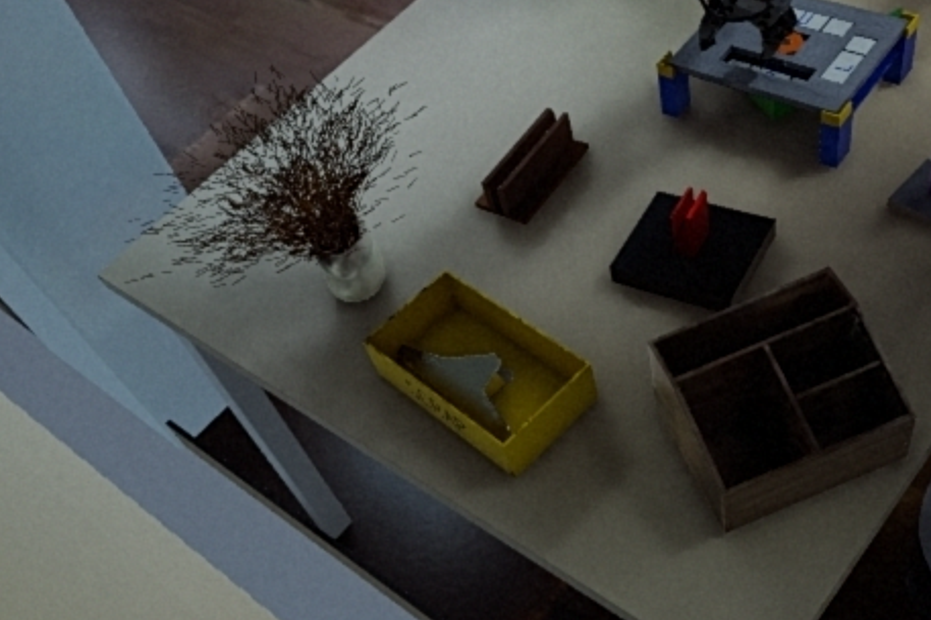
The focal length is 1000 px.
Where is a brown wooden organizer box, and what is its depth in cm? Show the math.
Location: (805, 410)
Edges: (674, 442), (883, 354)
Apparent size = sqrt((883 - 674)**2 + (442 - 354)**2) = 227 px
True size ~ 21.4 cm
Depth = focal length * true size / apparent size = 1000 * 21.4 / 227 = 94.3 cm
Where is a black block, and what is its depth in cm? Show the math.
Location: (693, 249)
Edges: (634, 226), (753, 273)
Apparent size = sqrt((753 - 634)**2 + (273 - 226)**2) = 128 px
True size ~ 15.6 cm
Depth = focal length * true size / apparent size = 1000 * 15.6 / 128 = 121.9 cm
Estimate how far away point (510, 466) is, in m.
1.030
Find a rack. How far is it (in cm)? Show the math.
Location: (557, 147)
Edges: (495, 213), (570, 124)
Apparent size = sqrt((570 - 495)**2 + (213 - 124)**2) = 116 px
True size ~ 15.6 cm
Depth = focal length * true size / apparent size = 1000 * 15.6 / 116 = 134.5 cm
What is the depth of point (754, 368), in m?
0.965
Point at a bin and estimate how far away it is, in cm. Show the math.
Location: (445, 311)
Edges: (442, 419), (519, 318)
Apparent size = sqrt((519 - 442)**2 + (419 - 318)**2) = 127 px
True size ~ 14.0 cm
Depth = focal length * true size / apparent size = 1000 * 14.0 / 127 = 110.2 cm
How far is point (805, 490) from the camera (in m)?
0.960
